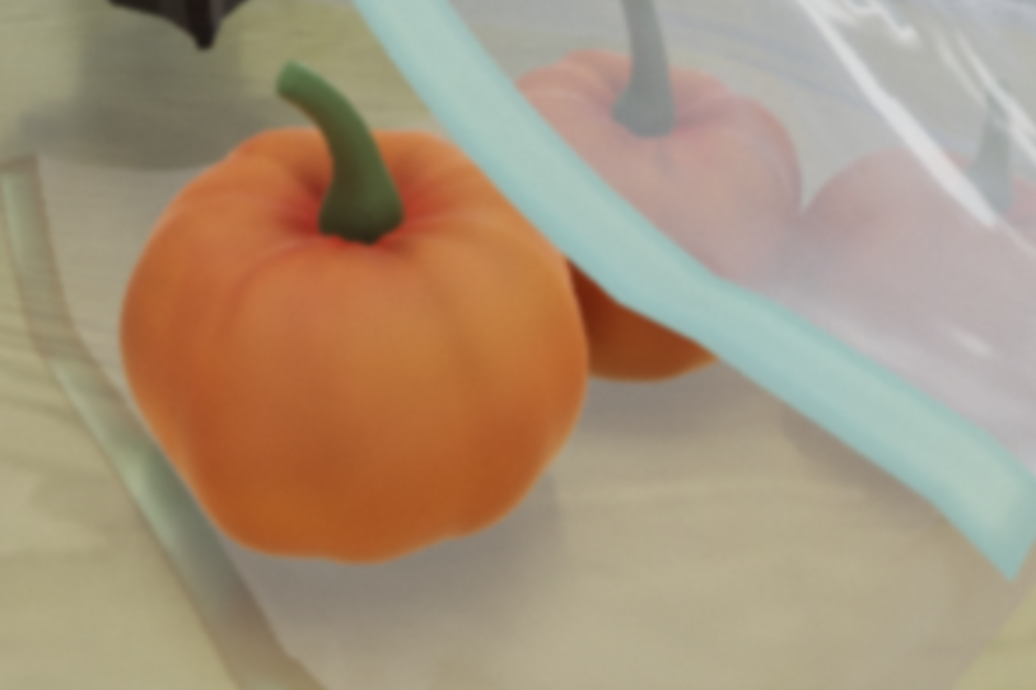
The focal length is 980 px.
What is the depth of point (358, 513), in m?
0.141
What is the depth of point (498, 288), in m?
0.145
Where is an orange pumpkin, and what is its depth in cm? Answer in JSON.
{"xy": [299, 397], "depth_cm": 13.5}
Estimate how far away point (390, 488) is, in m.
0.140
